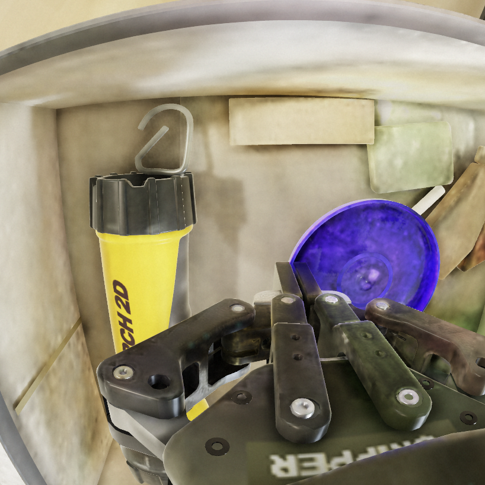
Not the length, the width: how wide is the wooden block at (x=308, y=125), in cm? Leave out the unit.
2.4

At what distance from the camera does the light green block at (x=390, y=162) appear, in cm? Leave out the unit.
18.1

